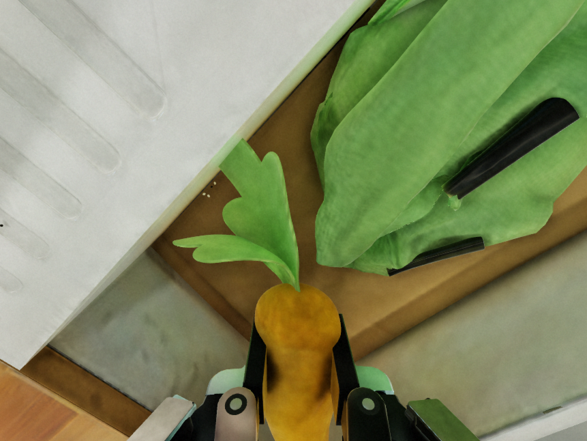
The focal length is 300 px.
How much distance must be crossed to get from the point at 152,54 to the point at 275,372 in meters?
0.11

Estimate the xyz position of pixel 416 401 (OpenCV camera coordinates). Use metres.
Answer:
(0.038, 0.056, 0.090)

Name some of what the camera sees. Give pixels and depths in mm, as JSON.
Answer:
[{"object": "orange carrot", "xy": [300, 347], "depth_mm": 107}]

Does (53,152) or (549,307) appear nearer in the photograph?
(53,152)

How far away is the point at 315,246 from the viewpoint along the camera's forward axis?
0.17 m

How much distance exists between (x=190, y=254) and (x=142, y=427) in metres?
0.12

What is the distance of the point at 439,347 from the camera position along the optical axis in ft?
0.53

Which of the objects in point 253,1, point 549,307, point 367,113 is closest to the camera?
point 253,1

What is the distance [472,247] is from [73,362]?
18.4cm

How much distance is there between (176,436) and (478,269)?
16.3 centimetres

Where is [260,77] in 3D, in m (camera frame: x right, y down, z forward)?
(-0.007, -0.029, 0.061)

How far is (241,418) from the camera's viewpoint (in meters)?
0.09

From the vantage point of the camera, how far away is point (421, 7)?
0.402 feet

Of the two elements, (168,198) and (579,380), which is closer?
(168,198)

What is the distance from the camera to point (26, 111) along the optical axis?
0.07 metres

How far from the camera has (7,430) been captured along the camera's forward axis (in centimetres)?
11.7

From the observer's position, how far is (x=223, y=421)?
0.09 metres

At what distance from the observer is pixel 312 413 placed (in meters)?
0.12
